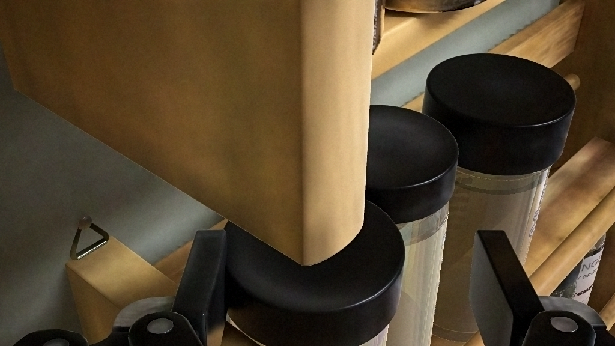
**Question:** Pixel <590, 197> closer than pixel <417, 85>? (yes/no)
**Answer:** no

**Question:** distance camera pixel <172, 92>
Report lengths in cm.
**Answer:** approximately 12.6 cm

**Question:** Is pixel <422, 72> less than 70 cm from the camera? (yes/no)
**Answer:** yes

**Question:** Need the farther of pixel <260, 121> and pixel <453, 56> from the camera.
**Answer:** pixel <453, 56>

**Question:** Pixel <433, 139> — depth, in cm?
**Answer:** approximately 22.4 cm

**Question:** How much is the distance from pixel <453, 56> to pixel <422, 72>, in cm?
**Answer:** approximately 2.5 cm

